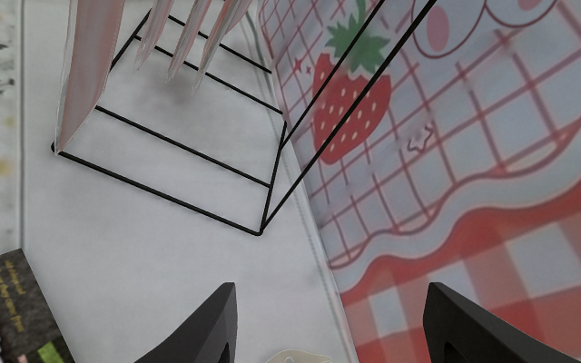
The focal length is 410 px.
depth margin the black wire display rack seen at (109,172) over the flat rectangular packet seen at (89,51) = 10 cm
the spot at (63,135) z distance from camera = 32 cm
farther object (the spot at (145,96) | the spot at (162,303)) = the spot at (145,96)
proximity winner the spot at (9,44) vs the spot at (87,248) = the spot at (87,248)
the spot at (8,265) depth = 30 cm
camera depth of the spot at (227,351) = 9 cm
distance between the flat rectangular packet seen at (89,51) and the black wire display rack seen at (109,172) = 14 cm
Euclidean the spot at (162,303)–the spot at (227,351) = 28 cm
